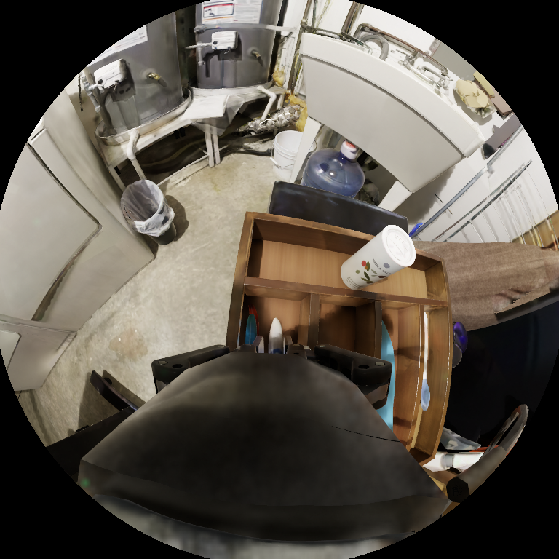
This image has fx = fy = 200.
Prompt: Distance to the trash bin at (152,203) exceeds distance to the point at (415,274) by how much? Reply in plain English.
Response: The trash bin at (152,203) is 595 millimetres farther back.

Prompt: How far away does the white can at (391,244) sit from the point where this was shot? Reply in plain English.
Response: About 153 millimetres.

Prompt: the point at (86,199) further than 200 millimetres from cam
Response: Yep.

Prompt: Between the point at (271,217) and the point at (86,213), which is further from where the shot was taken? Reply in plain English.
Response: The point at (86,213) is further away.

Prompt: Say the depth of the point at (202,221). Reply in plain English.
Response: Approximately 970 millimetres.

Prompt: Tell me the distance between the camera and the point at (212,492). Reply in plain English.
Response: Maybe 9 millimetres.

